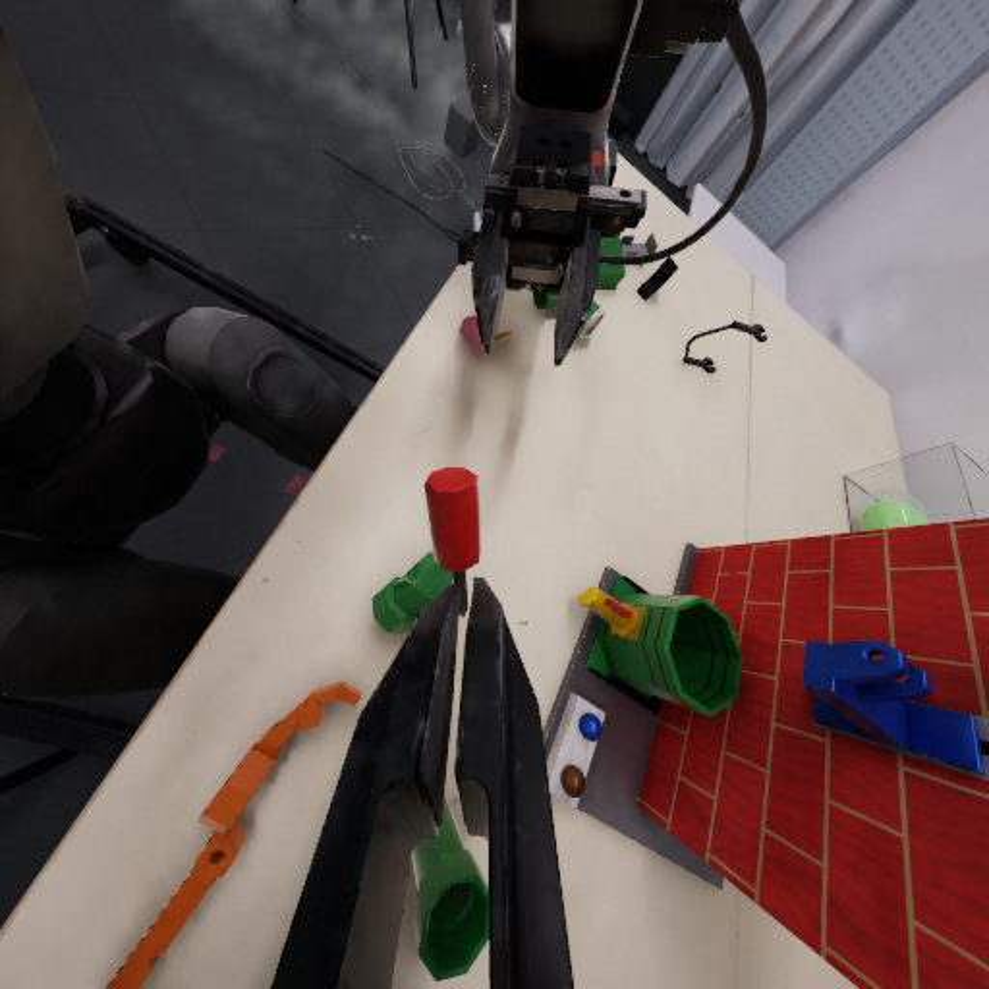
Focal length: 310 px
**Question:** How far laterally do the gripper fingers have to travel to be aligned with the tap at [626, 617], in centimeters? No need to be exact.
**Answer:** right: 10

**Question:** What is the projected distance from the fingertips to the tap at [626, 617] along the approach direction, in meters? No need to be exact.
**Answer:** 0.06

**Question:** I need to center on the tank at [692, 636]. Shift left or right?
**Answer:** right

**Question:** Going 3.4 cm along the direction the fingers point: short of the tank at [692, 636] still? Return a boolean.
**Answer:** true

